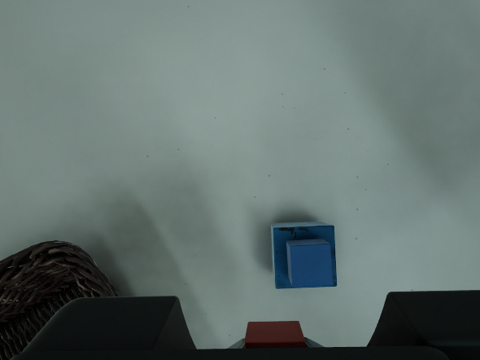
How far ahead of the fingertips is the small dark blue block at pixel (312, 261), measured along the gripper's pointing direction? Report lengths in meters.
About 0.066 m, forward only.

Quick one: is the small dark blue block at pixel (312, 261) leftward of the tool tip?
No

